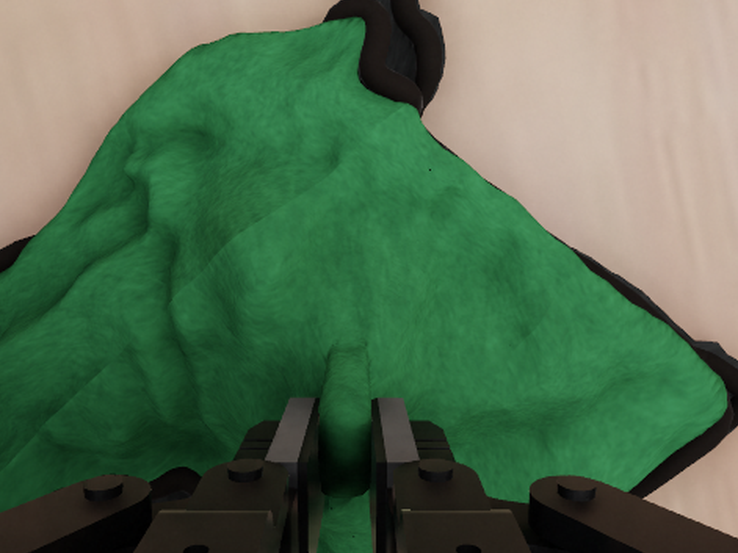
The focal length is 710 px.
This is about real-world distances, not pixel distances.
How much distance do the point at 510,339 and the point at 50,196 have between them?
0.137 m

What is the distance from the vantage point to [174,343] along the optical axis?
0.535 ft

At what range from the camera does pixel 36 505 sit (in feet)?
0.293

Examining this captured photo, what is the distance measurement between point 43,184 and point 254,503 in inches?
5.94

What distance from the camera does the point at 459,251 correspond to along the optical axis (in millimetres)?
175

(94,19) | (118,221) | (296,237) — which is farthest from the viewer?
(94,19)

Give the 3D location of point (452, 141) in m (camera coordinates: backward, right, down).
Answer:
(-0.207, 0.024, -0.039)

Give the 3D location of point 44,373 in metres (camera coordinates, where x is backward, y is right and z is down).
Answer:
(-0.169, -0.078, 0.023)

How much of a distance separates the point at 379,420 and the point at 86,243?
0.319ft

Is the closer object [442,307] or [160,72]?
[442,307]

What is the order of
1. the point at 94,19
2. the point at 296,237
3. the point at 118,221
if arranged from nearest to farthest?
the point at 296,237 < the point at 118,221 < the point at 94,19

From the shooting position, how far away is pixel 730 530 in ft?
0.728

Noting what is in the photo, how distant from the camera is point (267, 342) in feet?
0.496

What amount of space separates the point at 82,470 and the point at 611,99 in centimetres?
17.6

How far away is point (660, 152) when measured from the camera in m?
0.209

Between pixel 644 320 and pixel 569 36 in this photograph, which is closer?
pixel 644 320

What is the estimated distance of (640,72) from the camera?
207mm

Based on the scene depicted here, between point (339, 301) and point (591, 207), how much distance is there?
3.79 inches

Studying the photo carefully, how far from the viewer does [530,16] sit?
204 mm

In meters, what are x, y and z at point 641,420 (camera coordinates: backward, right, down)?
(-0.188, 0.072, 0.038)

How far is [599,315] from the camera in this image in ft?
0.578

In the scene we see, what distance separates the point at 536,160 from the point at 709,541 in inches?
5.62

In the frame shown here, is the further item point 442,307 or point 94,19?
point 94,19
